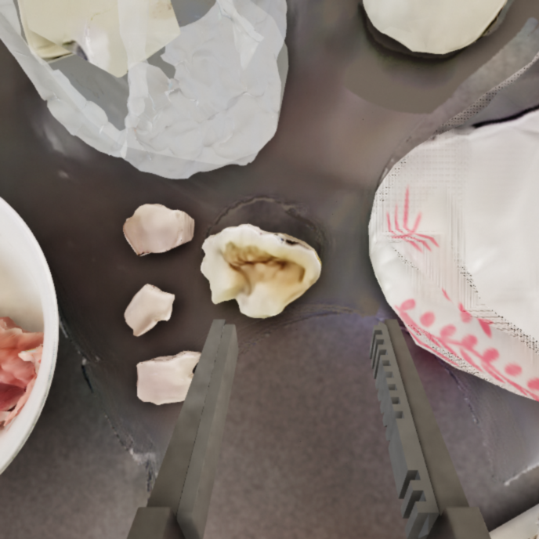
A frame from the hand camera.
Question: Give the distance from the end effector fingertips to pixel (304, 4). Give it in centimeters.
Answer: 23.7cm.

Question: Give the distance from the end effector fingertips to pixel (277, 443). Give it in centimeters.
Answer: 12.5cm.

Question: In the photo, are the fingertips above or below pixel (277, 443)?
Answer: Above.

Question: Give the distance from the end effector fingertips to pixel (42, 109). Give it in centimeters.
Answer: 25.8cm.

